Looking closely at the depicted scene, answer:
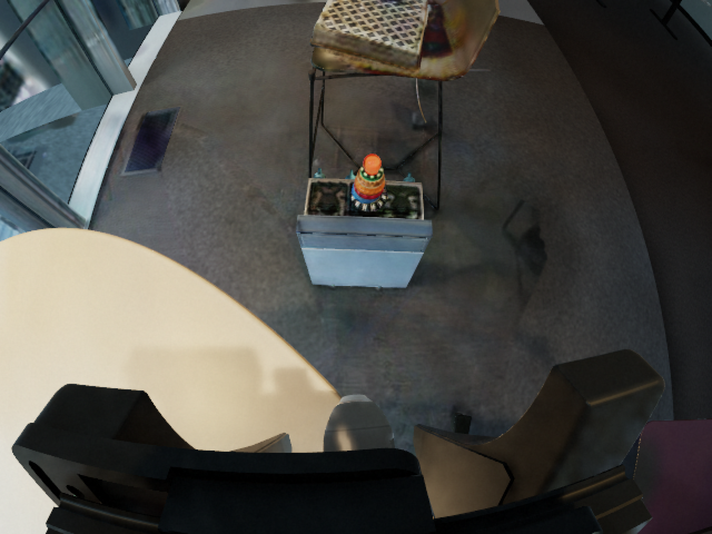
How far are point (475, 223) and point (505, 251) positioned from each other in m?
0.181

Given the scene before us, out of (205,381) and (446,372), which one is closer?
(205,381)

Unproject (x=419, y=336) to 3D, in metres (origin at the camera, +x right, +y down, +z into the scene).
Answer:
(0.241, 0.262, 1.323)

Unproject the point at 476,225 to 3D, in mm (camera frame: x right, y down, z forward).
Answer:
(523, -181, 1490)

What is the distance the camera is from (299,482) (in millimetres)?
35

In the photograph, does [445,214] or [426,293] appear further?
[445,214]

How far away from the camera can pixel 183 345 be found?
0.858 feet

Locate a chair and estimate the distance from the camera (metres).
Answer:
[443,42], 0.891 metres

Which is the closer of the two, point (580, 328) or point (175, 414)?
point (175, 414)

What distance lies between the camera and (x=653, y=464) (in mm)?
229

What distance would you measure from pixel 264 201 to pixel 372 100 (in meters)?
0.787

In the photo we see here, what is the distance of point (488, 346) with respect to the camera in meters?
1.311

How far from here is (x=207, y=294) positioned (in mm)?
275

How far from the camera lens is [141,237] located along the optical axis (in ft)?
4.738

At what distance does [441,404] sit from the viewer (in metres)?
1.235

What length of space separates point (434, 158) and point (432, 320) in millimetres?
766

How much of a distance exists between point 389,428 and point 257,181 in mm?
1547

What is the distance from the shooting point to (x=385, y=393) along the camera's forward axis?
1.248 meters

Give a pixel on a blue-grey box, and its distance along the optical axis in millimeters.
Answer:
(327, 225), 950 millimeters

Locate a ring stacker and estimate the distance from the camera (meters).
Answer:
(367, 190), 0.992 meters
